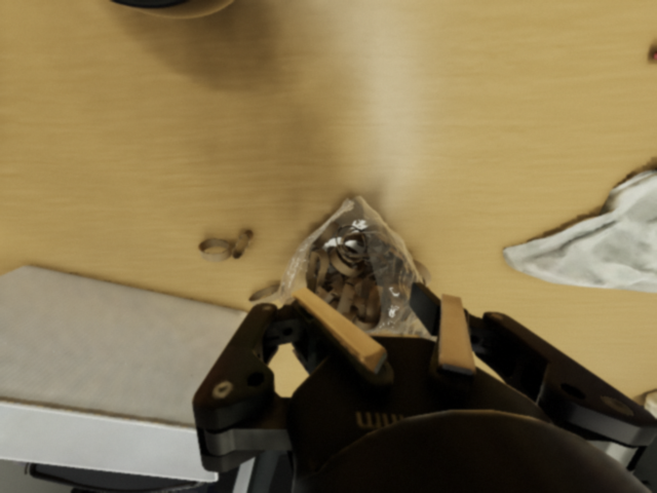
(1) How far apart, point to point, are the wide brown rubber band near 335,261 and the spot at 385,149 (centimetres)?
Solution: 12.7 centimetres
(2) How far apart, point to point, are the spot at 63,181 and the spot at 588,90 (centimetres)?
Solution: 54.3 centimetres
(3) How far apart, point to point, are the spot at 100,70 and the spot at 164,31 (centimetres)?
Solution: 7.4 centimetres
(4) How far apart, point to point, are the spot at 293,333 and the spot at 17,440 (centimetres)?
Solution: 62.0 centimetres
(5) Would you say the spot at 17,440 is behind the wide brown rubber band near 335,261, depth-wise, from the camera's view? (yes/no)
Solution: yes
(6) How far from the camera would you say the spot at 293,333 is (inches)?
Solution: 4.4 inches
